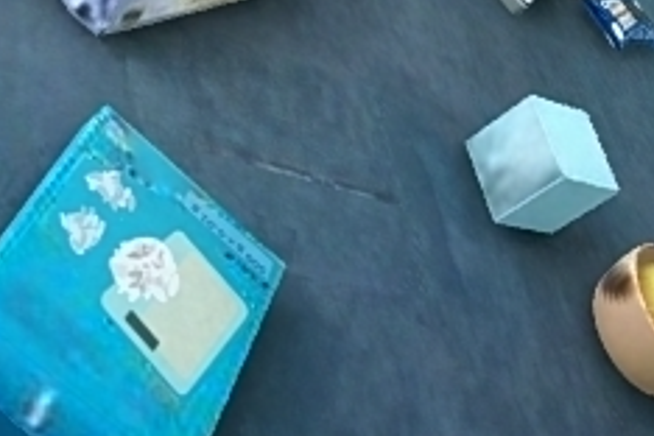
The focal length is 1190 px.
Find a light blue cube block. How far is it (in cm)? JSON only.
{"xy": [557, 174], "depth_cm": 83.3}
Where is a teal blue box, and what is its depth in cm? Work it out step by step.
Location: (160, 278)
Opposite edges: (0, 237), (217, 418)
Span in the image = sqrt((217 - 0)**2 + (418 - 237)**2) = 283 px
Real span ~ 13.1 cm
Distance = focal length * real span / span in the image = 1190 * 13.1 / 283 = 55.1 cm
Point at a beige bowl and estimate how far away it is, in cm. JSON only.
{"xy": [644, 364], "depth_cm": 85.3}
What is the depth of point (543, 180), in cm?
84.1
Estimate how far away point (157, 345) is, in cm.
55.9
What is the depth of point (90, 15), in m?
0.667
